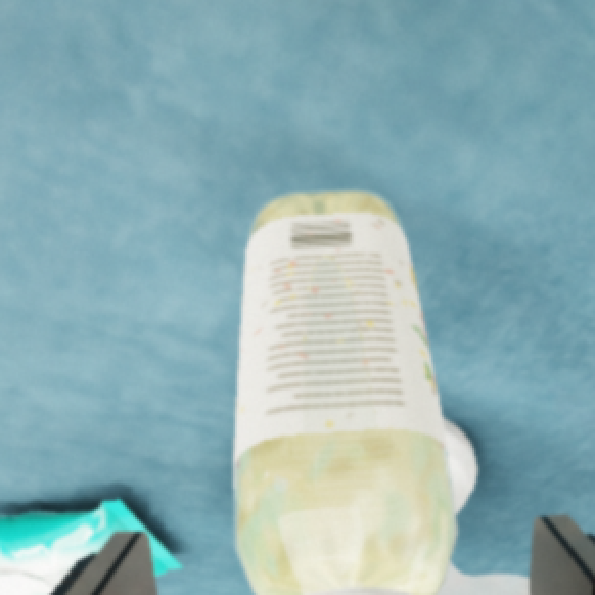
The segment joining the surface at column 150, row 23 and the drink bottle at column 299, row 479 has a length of 153 mm.
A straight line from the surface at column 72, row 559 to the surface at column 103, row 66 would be 300 mm long.
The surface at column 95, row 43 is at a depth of 210 mm.
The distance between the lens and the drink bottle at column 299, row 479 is 156 mm.
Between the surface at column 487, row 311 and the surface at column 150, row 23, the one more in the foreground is the surface at column 150, row 23.
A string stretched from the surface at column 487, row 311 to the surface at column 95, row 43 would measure 200 mm.
